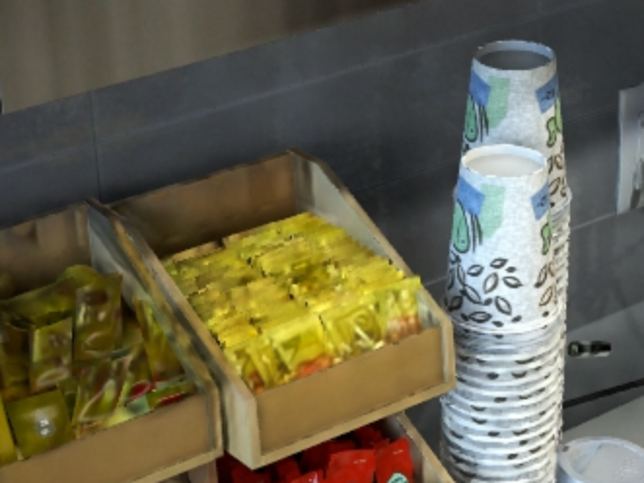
Who's closer to the camera, point (55, 302) or point (582, 10)? Point (55, 302)
Who's closer to the camera, point (250, 164) or point (629, 339)? Point (250, 164)
Who's closer to the camera, point (613, 246) or point (30, 298)? Point (30, 298)
Looking at this photo, what's the depth of point (296, 445) in m? Round it. 1.2 m
